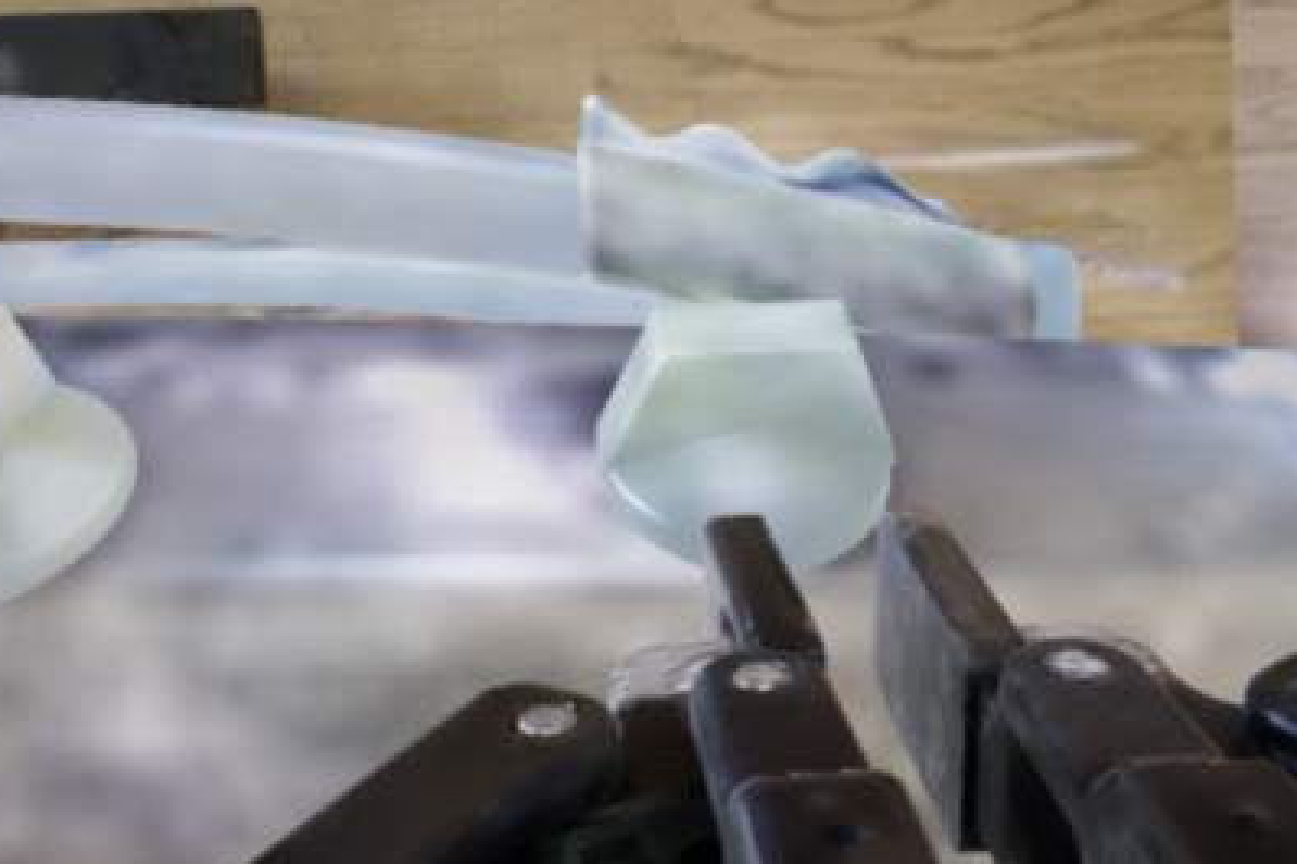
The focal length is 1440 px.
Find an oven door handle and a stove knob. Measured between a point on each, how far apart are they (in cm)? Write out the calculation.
Oven door handle: pixel (184, 161), depth ≈ 29.8 cm
Stove knob: pixel (773, 396), depth ≈ 22.6 cm
Difference across the image ≈ 12.3 cm
Depth difference = 29.8 - 22.6 = 7.2 cm
Straight-line distance = √(difference across the image² + depth difference²) = √(12.3² + 7.2²) = 14.3 cm
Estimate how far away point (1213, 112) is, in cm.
116.3
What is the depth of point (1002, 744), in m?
0.125
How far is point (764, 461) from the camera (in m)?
0.229
